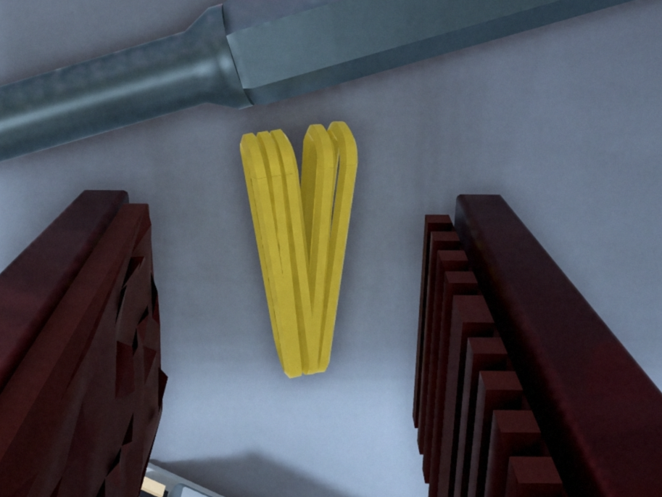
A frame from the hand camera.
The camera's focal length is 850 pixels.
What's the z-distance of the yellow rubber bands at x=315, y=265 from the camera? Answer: 7.6 centimetres
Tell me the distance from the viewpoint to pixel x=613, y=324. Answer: 9.2 centimetres
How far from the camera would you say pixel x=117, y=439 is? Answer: 6.0 centimetres
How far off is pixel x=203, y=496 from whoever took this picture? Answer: 9.6 centimetres
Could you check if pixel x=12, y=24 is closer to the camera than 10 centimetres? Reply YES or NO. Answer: YES
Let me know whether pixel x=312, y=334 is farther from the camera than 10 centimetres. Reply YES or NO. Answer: NO
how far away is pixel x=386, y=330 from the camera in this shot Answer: 9.2 centimetres
